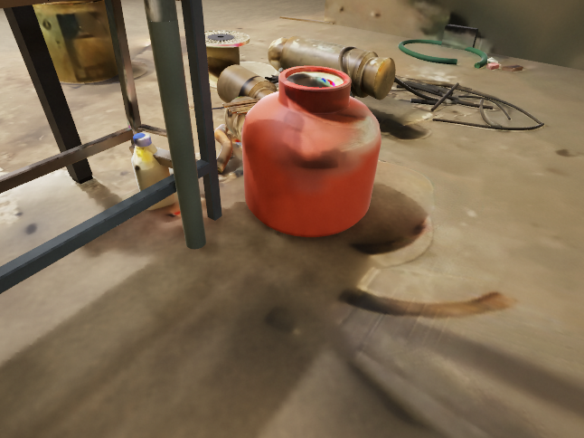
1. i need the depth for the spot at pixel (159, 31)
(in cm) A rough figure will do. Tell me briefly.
The camera sees the spot at pixel (159, 31) at a depth of 58 cm.
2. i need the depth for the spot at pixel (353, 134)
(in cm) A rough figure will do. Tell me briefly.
The camera sees the spot at pixel (353, 134) at a depth of 80 cm.
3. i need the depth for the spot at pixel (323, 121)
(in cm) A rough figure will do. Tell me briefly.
The camera sees the spot at pixel (323, 121) at a depth of 80 cm.
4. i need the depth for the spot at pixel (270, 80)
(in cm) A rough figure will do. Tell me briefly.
The camera sees the spot at pixel (270, 80) at a depth of 175 cm.
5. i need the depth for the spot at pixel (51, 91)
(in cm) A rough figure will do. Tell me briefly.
The camera sees the spot at pixel (51, 91) at a depth of 93 cm.
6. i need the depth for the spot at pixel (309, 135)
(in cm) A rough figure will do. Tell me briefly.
The camera sees the spot at pixel (309, 135) at a depth of 78 cm.
